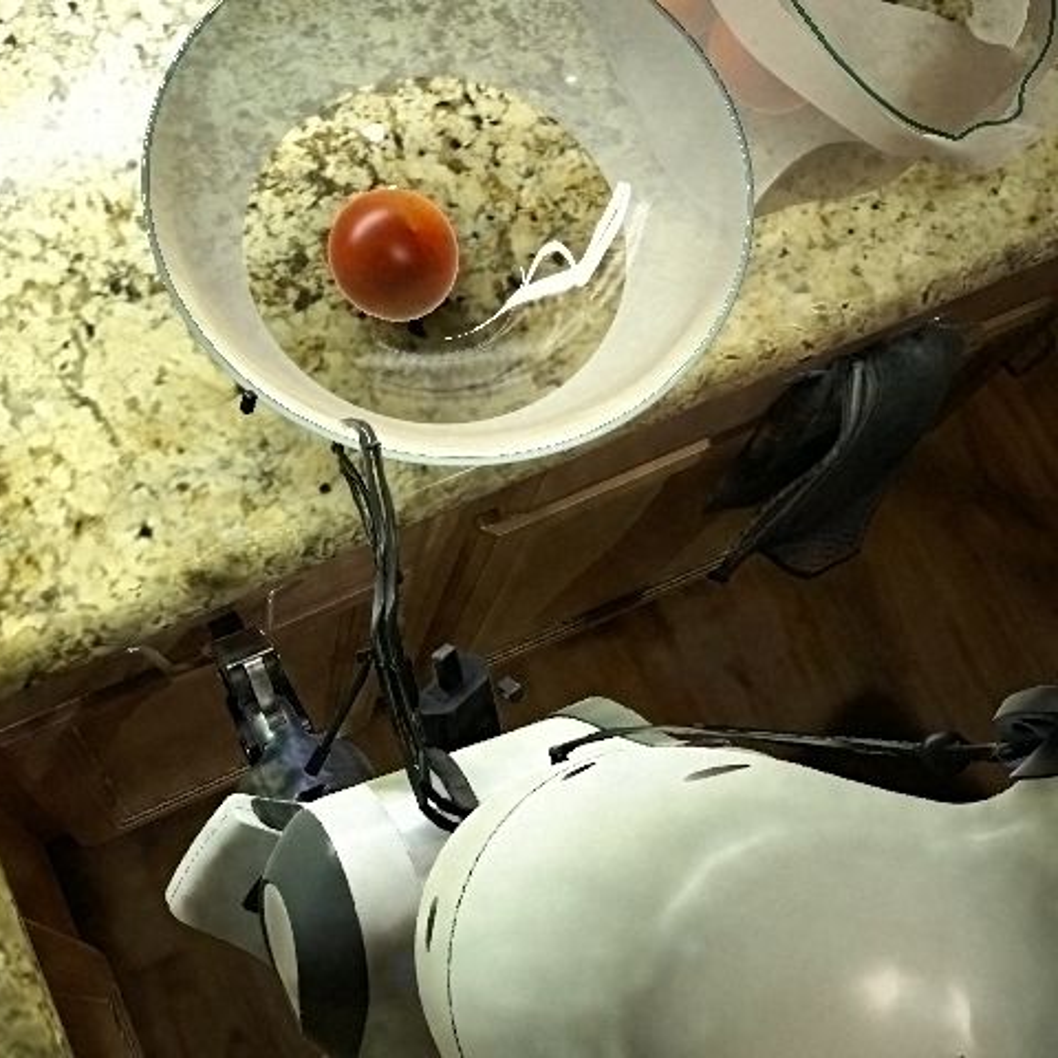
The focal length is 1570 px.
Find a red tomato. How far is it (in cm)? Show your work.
Pixel: (382, 252)
Opposite edges: (393, 187), (393, 321)
Size in the image = 321 - 187 = 134 px
Real size ≈ 6.7 cm
Depth = focal length * real size / size in the image = 1570 * 6.7 / 134 = 78.5 cm
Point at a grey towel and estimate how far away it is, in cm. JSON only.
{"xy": [867, 411], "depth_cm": 96.9}
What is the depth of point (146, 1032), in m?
1.587
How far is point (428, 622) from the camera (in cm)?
135.1
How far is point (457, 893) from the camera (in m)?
0.384
